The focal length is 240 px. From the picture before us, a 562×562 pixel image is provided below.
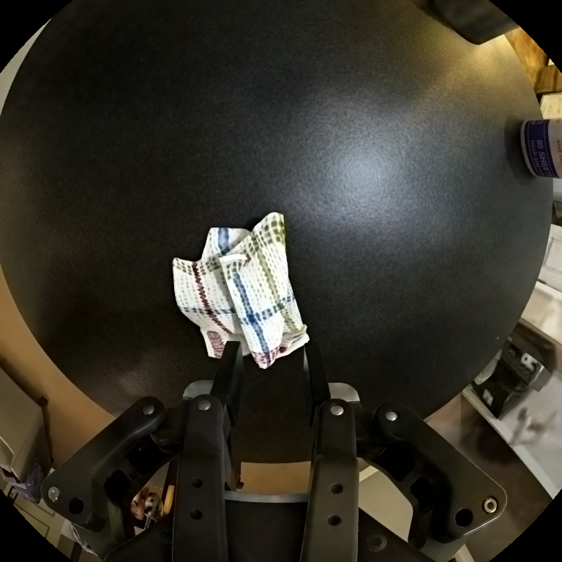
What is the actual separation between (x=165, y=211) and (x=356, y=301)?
0.231m

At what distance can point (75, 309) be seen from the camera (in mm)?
235

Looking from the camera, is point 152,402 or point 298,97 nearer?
point 152,402

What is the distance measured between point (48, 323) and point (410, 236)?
0.513 m

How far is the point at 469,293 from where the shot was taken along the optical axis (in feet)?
0.956

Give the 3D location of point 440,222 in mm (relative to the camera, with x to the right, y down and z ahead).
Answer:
(200, -73, 250)

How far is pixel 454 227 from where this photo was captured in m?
0.254

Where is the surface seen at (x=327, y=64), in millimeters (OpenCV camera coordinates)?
(49, -229, 179)

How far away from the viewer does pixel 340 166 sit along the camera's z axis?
0.219 m

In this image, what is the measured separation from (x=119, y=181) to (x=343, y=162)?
23.4cm

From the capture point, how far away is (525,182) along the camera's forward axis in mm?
240

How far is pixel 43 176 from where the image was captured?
0.174m

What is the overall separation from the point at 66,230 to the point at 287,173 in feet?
0.881

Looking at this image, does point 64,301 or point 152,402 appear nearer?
point 152,402

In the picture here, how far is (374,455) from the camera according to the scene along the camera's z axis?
0.067 meters

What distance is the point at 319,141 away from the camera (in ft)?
0.686

